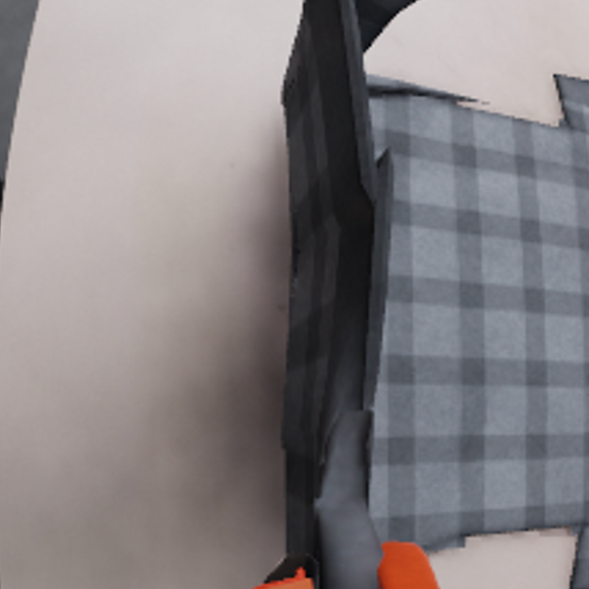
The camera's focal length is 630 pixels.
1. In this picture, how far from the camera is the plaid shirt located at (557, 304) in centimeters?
33.4 centimeters
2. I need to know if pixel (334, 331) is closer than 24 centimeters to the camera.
yep
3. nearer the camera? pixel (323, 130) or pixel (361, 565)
pixel (361, 565)
